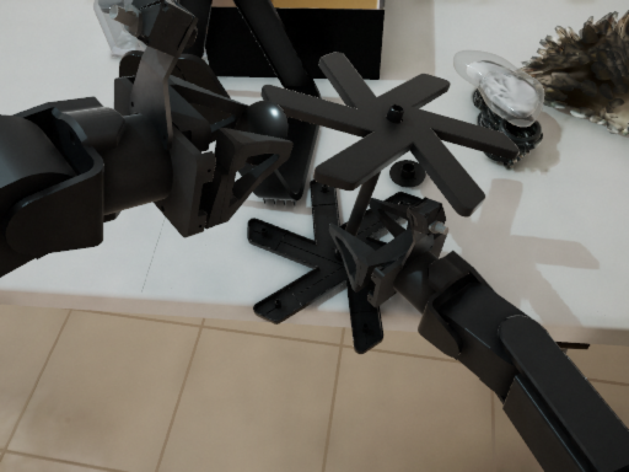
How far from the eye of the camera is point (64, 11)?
1014 mm

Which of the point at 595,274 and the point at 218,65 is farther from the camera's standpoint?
the point at 218,65

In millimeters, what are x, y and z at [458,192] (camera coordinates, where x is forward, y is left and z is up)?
(457, -126, 38)

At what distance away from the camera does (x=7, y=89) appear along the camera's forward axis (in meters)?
0.887

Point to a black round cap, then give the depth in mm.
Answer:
[413,170], 718 mm

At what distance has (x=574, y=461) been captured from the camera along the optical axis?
0.408 m

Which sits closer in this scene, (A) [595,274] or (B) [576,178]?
(A) [595,274]

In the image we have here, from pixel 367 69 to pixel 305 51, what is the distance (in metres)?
0.104

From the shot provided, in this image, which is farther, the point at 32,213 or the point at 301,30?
the point at 301,30

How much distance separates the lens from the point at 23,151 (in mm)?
273

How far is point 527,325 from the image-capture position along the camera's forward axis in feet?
1.586

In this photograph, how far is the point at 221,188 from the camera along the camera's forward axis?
1.105ft

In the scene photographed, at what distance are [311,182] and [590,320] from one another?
1.258 feet

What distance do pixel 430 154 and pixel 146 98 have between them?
0.894ft

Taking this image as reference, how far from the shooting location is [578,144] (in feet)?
2.474

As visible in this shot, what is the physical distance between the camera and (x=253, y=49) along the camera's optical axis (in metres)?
0.830

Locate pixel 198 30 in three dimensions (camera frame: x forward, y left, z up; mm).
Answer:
(762, 169, 300)

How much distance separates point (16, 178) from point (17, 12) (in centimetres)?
96.4
